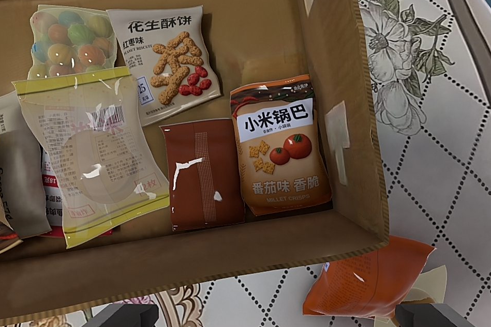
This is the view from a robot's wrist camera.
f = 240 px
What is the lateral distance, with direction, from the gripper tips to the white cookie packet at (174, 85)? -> 0.086 metres to the left
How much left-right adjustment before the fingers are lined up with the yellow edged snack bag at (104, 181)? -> 0.124 metres to the left
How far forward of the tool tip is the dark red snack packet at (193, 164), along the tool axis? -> 0.118 metres
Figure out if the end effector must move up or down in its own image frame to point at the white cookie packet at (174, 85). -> up
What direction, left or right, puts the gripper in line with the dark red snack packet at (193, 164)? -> left
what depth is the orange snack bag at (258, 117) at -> 0.196 metres
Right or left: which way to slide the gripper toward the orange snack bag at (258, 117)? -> left
